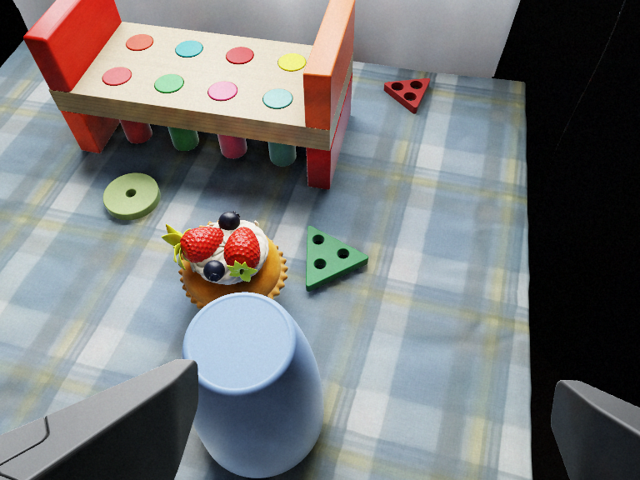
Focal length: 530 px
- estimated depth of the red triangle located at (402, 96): 483 mm.
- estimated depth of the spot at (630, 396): 945 mm.
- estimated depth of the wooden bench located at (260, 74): 412 mm.
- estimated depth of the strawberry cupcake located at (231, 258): 311 mm.
